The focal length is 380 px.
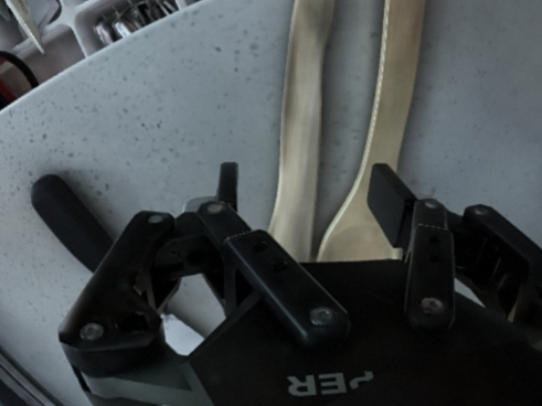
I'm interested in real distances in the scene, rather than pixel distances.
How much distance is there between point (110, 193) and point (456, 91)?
0.23 meters

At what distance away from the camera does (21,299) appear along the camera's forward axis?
0.916 feet

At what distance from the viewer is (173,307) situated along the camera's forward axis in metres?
0.28

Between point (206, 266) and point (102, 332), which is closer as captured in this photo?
point (102, 332)

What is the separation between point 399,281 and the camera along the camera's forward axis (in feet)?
0.31

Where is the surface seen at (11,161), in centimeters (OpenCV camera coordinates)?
(-17.5, -2.5, 21.6)

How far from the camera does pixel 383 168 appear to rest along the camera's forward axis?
0.16m

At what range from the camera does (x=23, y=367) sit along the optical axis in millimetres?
333

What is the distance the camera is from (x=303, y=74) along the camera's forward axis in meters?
0.19

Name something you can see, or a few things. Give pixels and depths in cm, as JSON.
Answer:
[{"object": "wooden utensil", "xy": [314, 33], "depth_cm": 18.4}]

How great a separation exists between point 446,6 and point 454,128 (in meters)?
0.08

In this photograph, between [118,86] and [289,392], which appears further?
[118,86]

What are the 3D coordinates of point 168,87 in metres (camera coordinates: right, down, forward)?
(-0.057, -0.064, 0.200)

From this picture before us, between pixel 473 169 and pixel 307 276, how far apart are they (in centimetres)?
19.9

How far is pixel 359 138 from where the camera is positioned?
0.22 metres

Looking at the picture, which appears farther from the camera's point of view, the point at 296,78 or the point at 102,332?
the point at 296,78

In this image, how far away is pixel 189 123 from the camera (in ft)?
0.69

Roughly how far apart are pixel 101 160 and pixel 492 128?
253 mm
